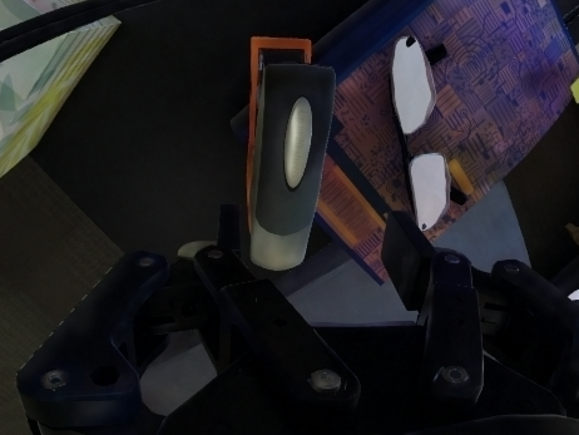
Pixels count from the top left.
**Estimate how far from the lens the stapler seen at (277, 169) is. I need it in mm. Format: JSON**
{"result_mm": 207}

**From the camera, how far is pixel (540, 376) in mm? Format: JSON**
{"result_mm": 112}

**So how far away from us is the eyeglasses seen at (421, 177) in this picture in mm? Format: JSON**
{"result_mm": 288}

